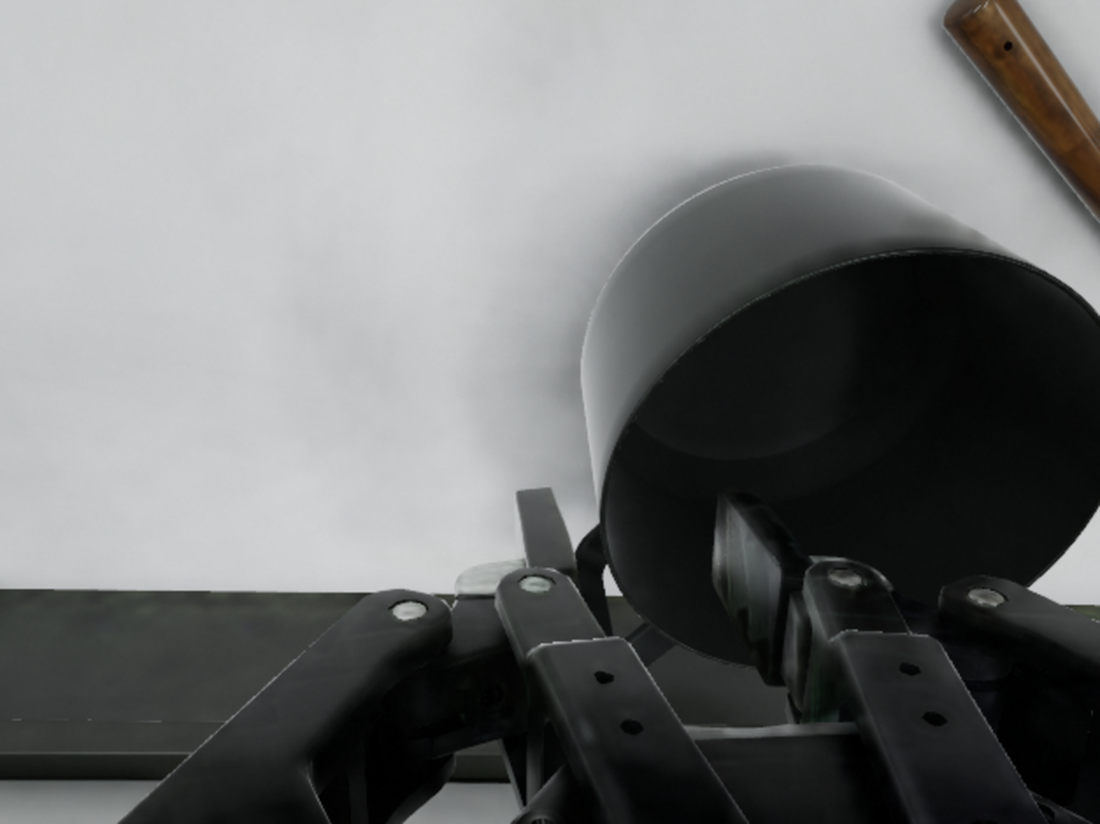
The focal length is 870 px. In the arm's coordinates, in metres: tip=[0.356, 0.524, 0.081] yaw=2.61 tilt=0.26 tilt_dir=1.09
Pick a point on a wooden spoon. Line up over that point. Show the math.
Wooden spoon: at (1021, 88)
Where the gripper would land: (567, 287)
Gap right in the picture: about 0.119 m
Gap up in the picture: about 0.063 m
Picture right, in the arm's axes = (cos(yaw), sin(yaw)) = (cos(2.61), sin(2.61)) = (-0.862, 0.507)
Picture up, in the arm's axes = (-sin(yaw), cos(yaw)) = (-0.507, -0.862)
Move = gap right * picture right + gap up * picture up = 0.119 * (-0.862, 0.507) + 0.063 * (-0.507, -0.862) = (-0.135, 0.006) m
Target = tip + move = (0.356, 0.524) + (-0.135, 0.006) = (0.221, 0.530) m
Length of the move = sqrt((-0.135)^2 + 0.006^2) = 0.135 m
Lined up already (within 0.02 m)? 0.135 >= 0.02, so no
